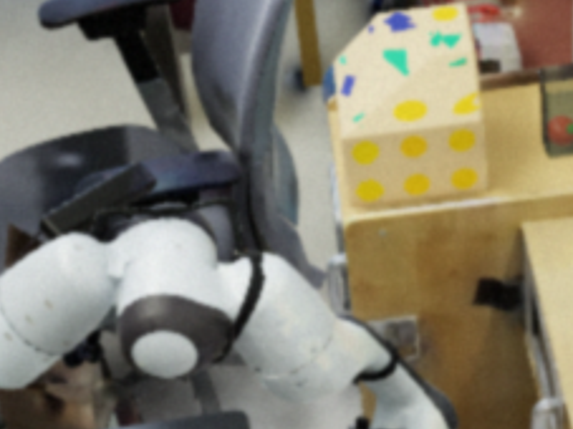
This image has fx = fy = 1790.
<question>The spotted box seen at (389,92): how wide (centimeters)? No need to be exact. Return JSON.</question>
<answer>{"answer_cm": 18}</answer>
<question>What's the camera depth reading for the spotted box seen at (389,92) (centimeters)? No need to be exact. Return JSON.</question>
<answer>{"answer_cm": 226}</answer>
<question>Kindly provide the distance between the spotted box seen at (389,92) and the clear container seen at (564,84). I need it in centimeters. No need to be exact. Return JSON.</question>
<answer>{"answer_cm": 25}</answer>
